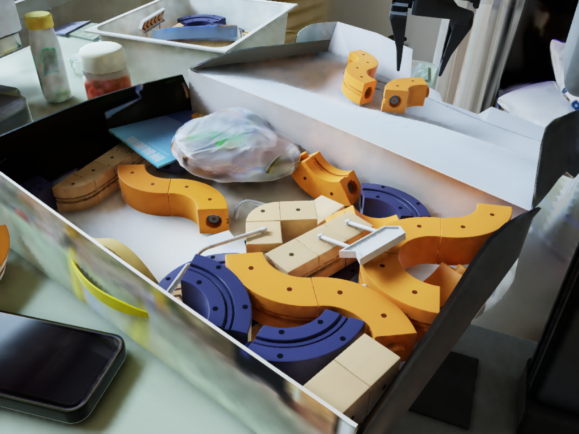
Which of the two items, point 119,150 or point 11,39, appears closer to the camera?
point 119,150

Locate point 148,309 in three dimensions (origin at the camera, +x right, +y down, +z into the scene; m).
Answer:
(-0.115, 0.075, 0.435)

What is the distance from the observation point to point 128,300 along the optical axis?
0.45 metres

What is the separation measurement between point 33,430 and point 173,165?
1.237ft

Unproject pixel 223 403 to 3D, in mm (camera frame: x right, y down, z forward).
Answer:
(-52, 147, 422)

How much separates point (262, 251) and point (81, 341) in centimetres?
17.3

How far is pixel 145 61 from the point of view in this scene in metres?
0.90

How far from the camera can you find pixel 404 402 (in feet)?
1.32

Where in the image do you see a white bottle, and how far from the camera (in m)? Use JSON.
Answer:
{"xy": [46, 61], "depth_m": 0.867}

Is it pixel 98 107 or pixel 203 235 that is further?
pixel 98 107

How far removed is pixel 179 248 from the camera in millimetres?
586

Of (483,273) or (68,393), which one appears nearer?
(68,393)

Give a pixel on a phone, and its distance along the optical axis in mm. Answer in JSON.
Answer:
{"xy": [44, 360], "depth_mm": 441}

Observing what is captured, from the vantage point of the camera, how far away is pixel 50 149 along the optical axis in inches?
25.43

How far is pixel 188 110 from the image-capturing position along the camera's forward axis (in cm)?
79.8

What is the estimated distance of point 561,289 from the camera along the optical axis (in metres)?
1.01

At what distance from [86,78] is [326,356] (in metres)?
0.56

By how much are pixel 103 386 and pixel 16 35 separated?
2.316 ft

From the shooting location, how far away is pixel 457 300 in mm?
412
